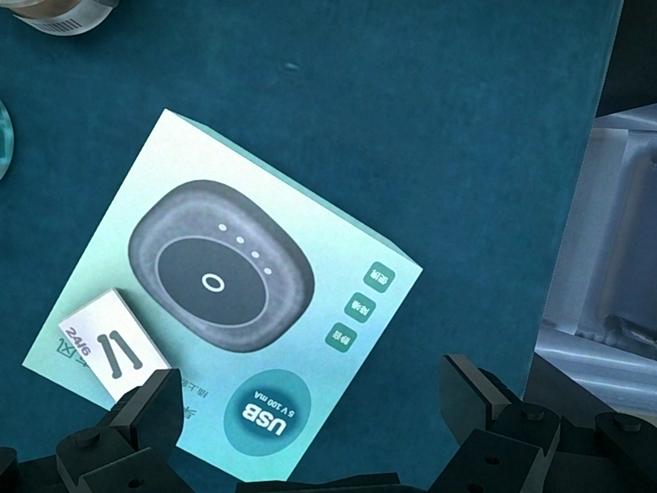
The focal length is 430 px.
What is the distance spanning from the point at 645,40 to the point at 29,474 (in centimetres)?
54.4

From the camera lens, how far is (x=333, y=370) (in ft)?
0.810

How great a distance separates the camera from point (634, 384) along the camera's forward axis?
2.399 feet

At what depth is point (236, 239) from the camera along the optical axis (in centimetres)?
23.5

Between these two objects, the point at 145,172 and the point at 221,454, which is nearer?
the point at 145,172

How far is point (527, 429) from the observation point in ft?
0.312

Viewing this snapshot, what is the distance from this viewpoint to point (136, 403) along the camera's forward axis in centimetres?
11.4

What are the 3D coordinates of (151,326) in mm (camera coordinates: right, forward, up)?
(-98, 239, -44)

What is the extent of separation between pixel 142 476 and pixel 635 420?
10.1cm

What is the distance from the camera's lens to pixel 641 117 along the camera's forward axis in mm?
687

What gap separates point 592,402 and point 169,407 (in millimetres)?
503

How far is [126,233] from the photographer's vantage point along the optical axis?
0.232 meters

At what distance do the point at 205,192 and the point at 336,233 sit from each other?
0.240 ft

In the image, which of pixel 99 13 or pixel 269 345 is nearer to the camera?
pixel 269 345

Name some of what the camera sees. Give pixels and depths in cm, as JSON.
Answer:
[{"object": "small white box", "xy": [104, 327], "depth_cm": 22.1}]

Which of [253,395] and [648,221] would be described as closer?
[253,395]

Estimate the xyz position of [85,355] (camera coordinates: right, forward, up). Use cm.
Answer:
(-12.4, 22.2, -5.6)

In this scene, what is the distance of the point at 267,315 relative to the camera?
241 mm
